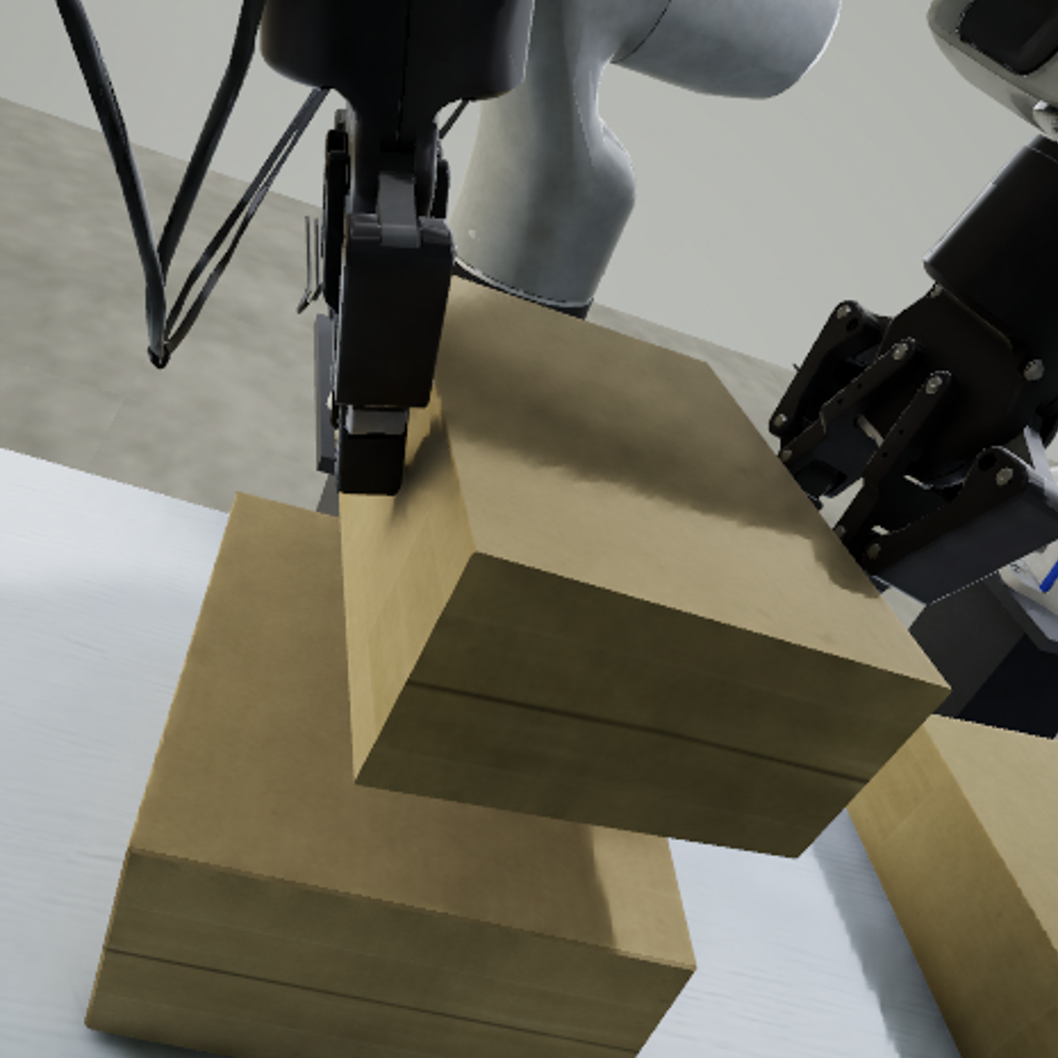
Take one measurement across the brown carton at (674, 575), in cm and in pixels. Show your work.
Actual size ≈ 18.6 cm
Endpoints: (341, 519), (893, 613)
Size in the image = √((893 - 341)² + (613 - 519)²) = 560 px
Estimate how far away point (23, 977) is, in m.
0.398
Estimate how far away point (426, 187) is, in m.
0.289
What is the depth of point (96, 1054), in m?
0.384
